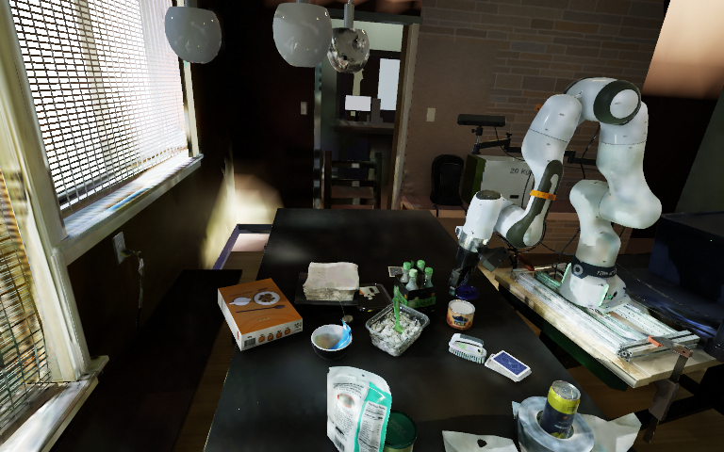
0.14 m: is the orange box wider than that?
yes
How far does the chair at (378, 178) sit from the orange box at (254, 312)?
about 1.62 m
I'm trying to tell which is farther from the camera, the chair at (378, 178) or the orange box.
the chair
